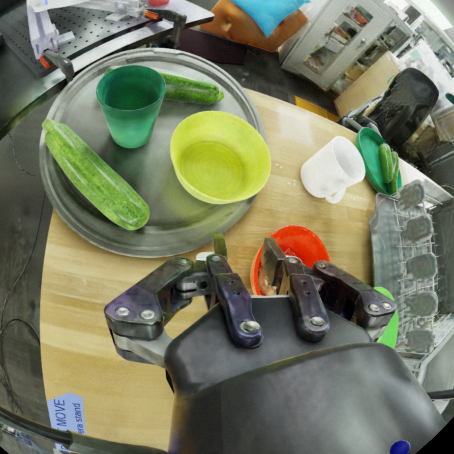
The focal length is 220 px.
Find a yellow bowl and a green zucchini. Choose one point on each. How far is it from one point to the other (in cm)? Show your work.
Yellow bowl: at (242, 163), depth ≈ 29.9 cm
Green zucchini: at (120, 206), depth ≈ 20.3 cm
Difference in the image plane ≈ 14.2 cm
Depth difference = 29.9 − 20.3 = 9.6 cm
Total distance = √(difference in the image plane² + depth difference²) = √(14.2² + 9.6²) = 17.1 cm
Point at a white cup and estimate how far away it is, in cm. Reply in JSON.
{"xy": [325, 178], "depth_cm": 28.3}
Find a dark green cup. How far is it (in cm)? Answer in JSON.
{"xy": [129, 125], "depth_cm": 21.1}
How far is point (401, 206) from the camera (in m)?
0.289
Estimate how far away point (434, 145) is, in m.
0.825
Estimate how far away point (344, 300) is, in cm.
10.2
